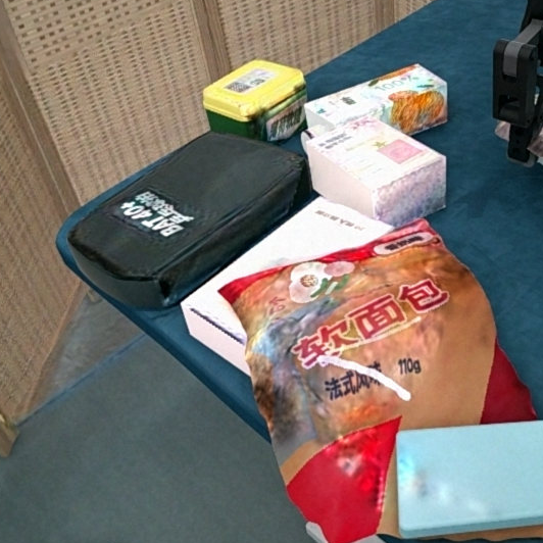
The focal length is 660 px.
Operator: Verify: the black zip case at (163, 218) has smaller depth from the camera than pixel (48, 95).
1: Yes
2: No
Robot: 1
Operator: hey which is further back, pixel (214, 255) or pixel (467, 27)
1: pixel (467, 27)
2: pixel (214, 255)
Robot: 1
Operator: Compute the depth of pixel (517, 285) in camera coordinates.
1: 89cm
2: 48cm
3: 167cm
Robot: 2
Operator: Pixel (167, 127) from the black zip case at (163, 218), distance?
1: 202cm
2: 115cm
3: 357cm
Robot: 2
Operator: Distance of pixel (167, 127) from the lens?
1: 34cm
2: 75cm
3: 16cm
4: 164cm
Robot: 4
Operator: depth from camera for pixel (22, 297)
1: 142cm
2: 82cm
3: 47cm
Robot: 1
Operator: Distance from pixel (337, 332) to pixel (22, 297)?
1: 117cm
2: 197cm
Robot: 1
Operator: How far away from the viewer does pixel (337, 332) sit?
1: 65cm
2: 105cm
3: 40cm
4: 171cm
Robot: 3
